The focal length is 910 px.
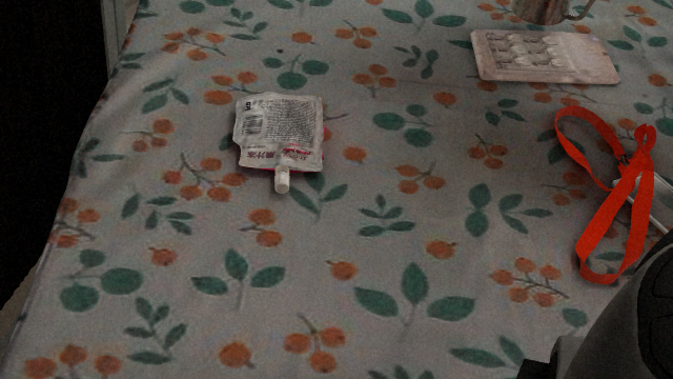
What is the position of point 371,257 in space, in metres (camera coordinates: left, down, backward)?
(-0.033, 0.063, -0.852)

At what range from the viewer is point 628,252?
88.2cm

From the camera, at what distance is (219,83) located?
1031 mm

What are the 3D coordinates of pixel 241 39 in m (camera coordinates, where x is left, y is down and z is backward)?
(0.115, -0.181, -1.100)

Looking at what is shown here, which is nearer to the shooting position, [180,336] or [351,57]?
[180,336]

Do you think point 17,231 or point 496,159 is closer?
point 496,159

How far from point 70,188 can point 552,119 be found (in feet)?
1.744

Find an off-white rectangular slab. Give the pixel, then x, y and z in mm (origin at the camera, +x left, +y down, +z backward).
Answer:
(563, 55), at (-276, -163, -1109)

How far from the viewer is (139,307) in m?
0.784

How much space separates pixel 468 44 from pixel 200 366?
578mm

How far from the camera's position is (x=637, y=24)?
1.206m

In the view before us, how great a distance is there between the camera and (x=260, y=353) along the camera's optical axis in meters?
0.760

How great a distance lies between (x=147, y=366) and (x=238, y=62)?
0.438m

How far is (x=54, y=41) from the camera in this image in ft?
4.452

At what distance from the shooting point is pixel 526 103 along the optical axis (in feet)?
3.455

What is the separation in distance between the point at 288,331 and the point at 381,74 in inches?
15.75

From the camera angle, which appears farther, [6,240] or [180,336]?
[6,240]

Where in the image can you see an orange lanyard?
(620, 195)

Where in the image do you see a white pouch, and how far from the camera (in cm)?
(296, 138), 93.6 cm

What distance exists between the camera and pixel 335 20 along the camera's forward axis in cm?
115.0
